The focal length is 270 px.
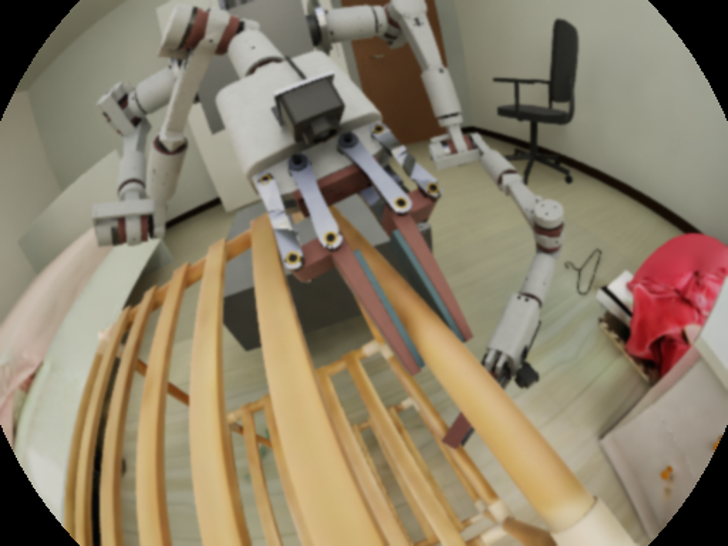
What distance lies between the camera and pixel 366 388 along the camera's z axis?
0.362m

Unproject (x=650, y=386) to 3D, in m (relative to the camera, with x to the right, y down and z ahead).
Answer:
(0.871, 0.344, 0.437)

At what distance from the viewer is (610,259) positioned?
34.01 inches

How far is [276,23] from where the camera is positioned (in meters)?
0.374

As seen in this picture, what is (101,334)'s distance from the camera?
0.219 meters

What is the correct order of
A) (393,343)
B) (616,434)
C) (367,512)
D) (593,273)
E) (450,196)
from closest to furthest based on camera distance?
(367,512) < (393,343) < (616,434) < (593,273) < (450,196)

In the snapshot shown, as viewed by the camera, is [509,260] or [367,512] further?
[509,260]

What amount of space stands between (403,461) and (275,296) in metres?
0.262

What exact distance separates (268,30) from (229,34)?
36.3 cm

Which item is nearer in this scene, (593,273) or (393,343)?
(393,343)

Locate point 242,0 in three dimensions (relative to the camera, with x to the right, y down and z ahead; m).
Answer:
(-0.278, -0.623, 0.349)

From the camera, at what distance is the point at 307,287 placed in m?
0.610

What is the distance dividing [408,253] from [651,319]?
0.926 metres

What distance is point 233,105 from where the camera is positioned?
0.131 metres

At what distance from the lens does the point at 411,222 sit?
0.123 meters

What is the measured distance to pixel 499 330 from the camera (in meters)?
0.297

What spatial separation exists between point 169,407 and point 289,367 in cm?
107.5

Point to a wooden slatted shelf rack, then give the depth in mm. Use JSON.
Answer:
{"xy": [324, 501], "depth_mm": 65}
